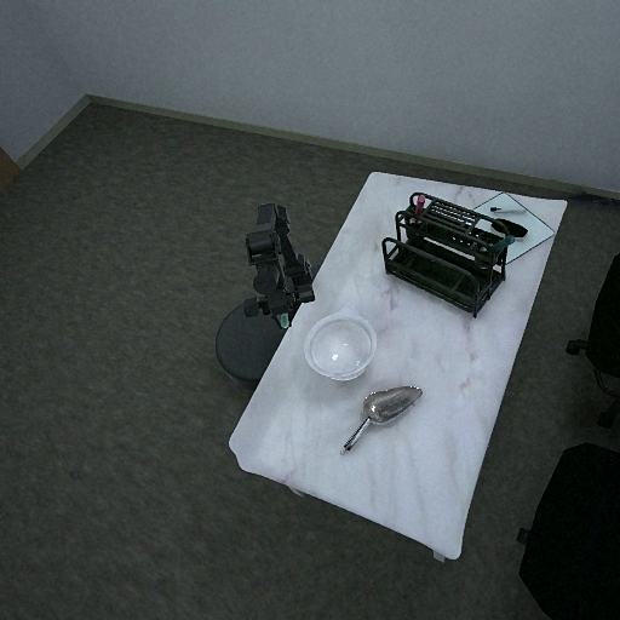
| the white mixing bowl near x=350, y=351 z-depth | 5ft |
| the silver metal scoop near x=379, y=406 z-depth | 5ft |
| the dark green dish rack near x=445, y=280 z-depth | 5ft |
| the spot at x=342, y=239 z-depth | 6ft |
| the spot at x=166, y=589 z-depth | 7ft |
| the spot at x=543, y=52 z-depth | 7ft |
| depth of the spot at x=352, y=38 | 8ft |
